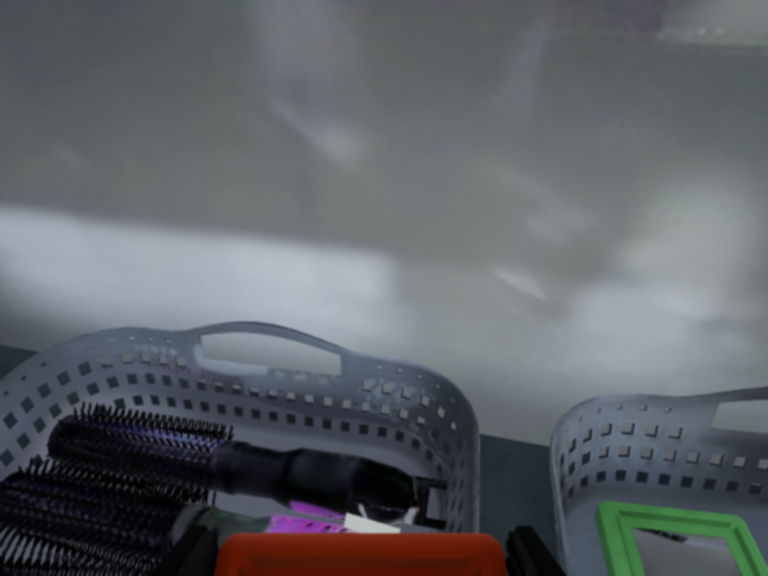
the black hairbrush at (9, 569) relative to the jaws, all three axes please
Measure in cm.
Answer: Approximately 15.5 cm to the left, 5.2 cm down and 7.2 cm forward.
